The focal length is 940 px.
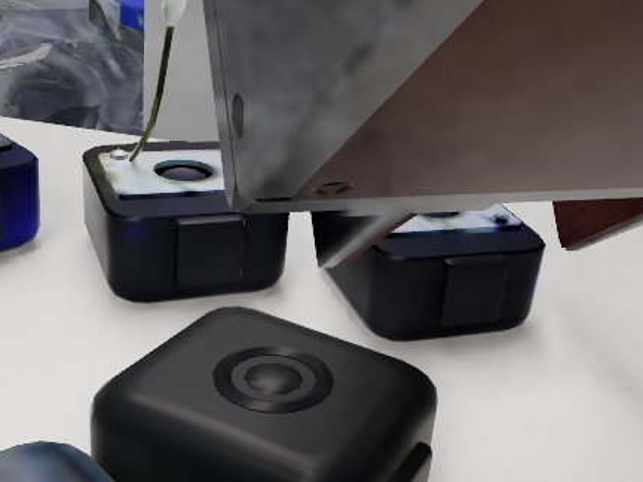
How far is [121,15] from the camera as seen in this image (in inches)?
29.06

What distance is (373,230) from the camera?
178mm

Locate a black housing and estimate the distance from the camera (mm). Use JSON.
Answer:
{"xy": [331, 433], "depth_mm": 150}

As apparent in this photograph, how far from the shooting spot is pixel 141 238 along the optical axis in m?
0.222

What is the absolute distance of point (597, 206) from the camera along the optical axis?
0.700ft

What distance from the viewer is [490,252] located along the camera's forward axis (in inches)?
8.67

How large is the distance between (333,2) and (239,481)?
0.294 ft

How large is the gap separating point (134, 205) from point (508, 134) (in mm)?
146

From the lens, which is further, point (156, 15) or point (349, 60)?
point (156, 15)

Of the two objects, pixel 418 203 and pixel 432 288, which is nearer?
pixel 418 203

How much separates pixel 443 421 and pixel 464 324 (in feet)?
0.103

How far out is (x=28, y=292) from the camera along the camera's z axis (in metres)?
0.234

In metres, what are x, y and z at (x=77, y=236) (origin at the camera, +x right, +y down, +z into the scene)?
(-0.068, -0.001, 0.265)

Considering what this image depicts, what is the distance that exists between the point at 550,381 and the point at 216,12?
0.451ft

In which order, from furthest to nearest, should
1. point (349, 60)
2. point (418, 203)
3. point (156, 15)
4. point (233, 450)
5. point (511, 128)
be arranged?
point (156, 15)
point (233, 450)
point (418, 203)
point (511, 128)
point (349, 60)

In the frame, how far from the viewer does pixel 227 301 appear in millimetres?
239

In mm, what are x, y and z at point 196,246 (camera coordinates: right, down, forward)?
(-30, 1, 224)

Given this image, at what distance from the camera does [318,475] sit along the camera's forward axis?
141 mm
